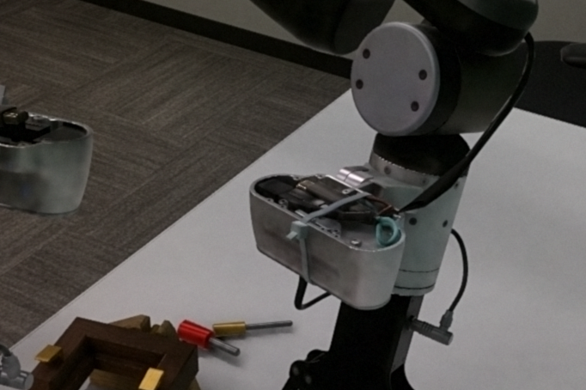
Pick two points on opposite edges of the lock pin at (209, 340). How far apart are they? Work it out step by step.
Physical size: about 5.6 cm
Edge pixels: (178, 327), (240, 353)
Size in pixels = sqrt((240 - 178)^2 + (353 - 327)^2) = 67 px
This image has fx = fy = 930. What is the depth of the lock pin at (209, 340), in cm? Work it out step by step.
Distance from the camera = focal length * physical size / size in pixels = 930 * 5.6 / 67 = 77.7 cm
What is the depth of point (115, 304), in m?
0.779
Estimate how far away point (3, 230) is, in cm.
214.3
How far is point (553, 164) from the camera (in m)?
1.007
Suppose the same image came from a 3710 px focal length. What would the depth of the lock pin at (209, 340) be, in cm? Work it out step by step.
Distance from the camera = focal length * physical size / size in pixels = 3710 * 5.6 / 67 = 310.1 cm
